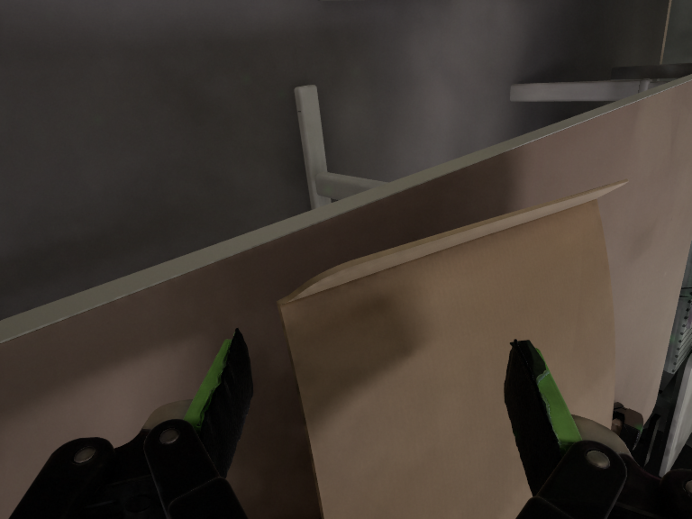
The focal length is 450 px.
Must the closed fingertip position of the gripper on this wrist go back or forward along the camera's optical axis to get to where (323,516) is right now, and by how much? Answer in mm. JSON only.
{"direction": "back", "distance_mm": 20}

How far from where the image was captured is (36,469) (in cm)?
15.6

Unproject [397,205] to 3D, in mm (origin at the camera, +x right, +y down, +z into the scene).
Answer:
(28, -29, 244)

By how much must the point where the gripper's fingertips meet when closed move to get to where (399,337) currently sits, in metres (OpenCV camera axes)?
(0.008, -0.002, 0.003)

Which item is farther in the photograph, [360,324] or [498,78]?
[498,78]

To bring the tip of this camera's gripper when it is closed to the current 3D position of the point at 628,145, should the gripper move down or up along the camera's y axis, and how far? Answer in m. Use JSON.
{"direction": "up", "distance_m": 0.142}

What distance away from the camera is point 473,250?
0.655 feet

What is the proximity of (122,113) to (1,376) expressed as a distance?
36.41 inches

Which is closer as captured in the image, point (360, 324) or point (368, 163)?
point (360, 324)

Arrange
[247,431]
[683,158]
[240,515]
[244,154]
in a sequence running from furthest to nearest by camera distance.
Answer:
[244,154]
[683,158]
[247,431]
[240,515]

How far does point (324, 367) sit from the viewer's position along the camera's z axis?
5.70 inches

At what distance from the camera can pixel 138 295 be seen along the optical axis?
0.539 ft

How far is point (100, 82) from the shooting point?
890mm

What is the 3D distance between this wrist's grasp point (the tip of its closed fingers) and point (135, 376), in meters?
0.093

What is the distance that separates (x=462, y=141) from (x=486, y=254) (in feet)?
5.244

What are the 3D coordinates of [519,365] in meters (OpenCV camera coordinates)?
(0.053, 0.032, 0.137)

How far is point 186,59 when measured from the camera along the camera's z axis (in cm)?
98.4

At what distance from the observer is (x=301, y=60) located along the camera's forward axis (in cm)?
116.9

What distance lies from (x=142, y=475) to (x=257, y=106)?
111.3cm

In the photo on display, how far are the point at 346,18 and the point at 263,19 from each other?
262 mm

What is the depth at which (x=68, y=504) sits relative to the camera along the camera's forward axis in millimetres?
94

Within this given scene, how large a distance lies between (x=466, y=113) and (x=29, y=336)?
1.714m

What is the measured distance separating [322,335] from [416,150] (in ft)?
4.831

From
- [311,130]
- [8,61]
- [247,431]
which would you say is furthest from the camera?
[311,130]

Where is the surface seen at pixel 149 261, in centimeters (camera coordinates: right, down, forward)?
(-45.2, 0.5, 103.9)

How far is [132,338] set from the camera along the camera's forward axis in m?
0.167

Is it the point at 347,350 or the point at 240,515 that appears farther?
the point at 347,350
